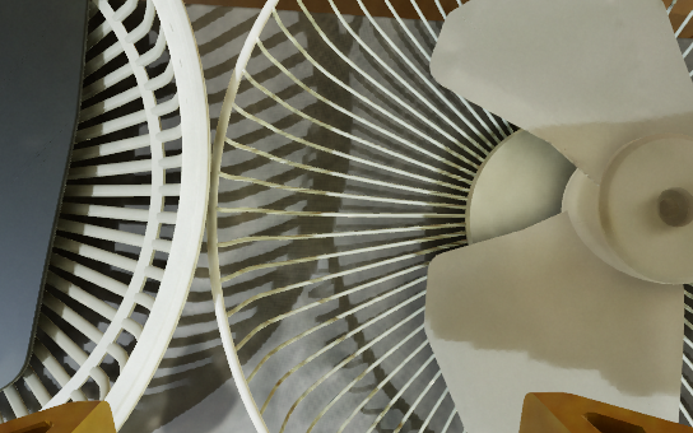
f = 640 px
The distance from the camera to the cream wire fan guard at pixel [531, 180] is 22.9 cm.
The estimated depth of the fan blade at pixel [645, 238] from the camera is 20.0 cm.
As for point [129, 242] and point [205, 103], the farther away is point [129, 242].
From where the picture was taken, point [387, 269] is about 22.9 cm away.
The camera's distance to point [214, 410] comes out to 22.1 cm.
